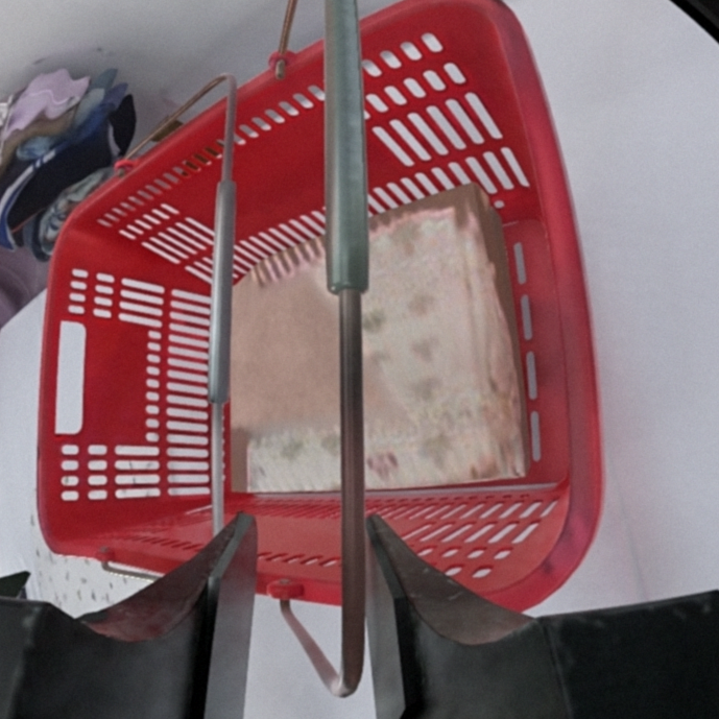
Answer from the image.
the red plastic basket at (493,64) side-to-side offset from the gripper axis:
Right 11 centimeters
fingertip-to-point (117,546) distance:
29 centimeters
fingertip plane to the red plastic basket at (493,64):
25 centimeters
